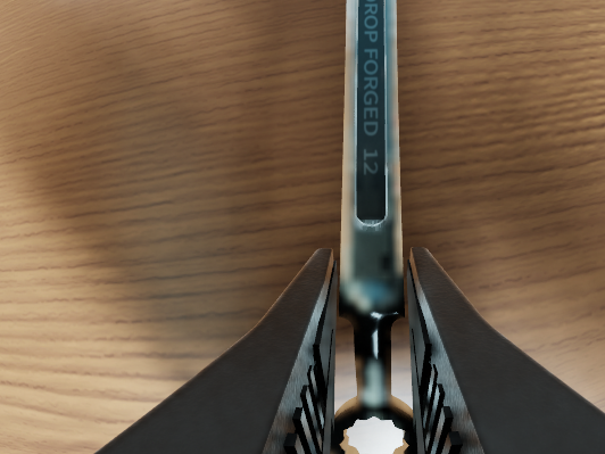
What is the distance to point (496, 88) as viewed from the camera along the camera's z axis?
0.411ft

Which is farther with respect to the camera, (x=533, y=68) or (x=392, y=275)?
(x=533, y=68)

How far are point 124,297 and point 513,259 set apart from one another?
0.12 m

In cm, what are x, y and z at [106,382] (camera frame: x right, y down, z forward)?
(-6.8, 5.5, 13.9)

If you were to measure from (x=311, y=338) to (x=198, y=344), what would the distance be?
79mm

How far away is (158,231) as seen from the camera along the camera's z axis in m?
0.14

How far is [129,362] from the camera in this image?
138mm

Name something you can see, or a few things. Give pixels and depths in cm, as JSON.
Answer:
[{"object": "silver wrench", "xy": [371, 197], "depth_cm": 7.9}]

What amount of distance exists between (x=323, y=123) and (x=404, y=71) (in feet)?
0.10

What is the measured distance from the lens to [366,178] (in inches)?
3.14

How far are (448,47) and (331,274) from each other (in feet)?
0.28

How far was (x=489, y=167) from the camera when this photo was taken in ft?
0.41

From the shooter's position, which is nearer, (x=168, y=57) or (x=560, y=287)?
(x=560, y=287)

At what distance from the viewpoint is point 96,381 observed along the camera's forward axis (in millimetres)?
140

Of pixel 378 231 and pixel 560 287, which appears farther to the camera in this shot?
pixel 560 287

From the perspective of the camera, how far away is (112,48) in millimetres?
146

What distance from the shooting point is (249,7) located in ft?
0.46

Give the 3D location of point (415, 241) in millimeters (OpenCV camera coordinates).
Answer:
(32, 5, 127)
